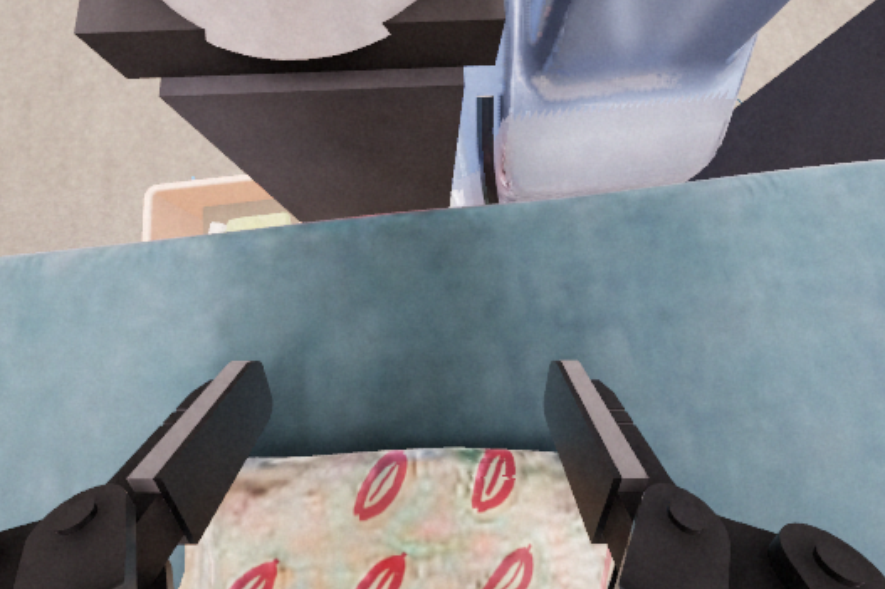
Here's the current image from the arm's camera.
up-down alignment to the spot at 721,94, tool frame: up 10.0 centimetres
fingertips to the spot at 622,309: right 8.4 centimetres / up 0.4 centimetres / forward 3.2 centimetres
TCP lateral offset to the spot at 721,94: right 30.0 centimetres
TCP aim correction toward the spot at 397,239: left 0.8 centimetres / up 2.8 centimetres
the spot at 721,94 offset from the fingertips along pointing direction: 30.2 centimetres
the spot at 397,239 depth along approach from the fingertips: 4.8 centimetres
